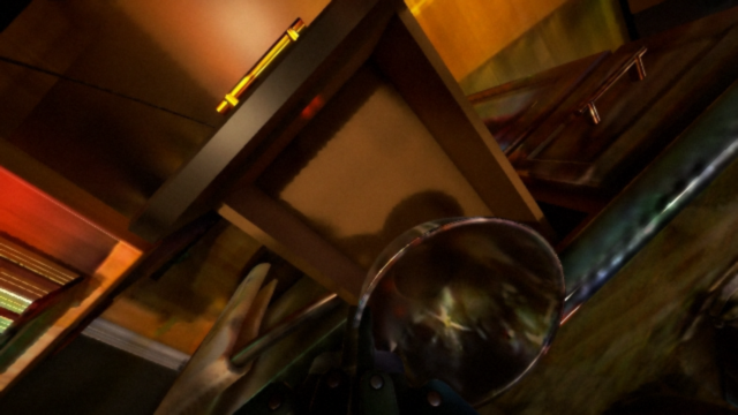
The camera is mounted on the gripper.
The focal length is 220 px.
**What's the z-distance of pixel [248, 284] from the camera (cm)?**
About 51.9 cm.

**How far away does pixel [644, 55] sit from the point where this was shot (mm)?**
About 312 mm.

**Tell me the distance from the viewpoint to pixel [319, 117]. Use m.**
About 0.262 m.

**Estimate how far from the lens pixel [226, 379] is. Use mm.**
About 336 mm.

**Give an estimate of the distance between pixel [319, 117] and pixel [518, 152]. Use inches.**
About 12.3 in.

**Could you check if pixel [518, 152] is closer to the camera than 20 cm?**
No.

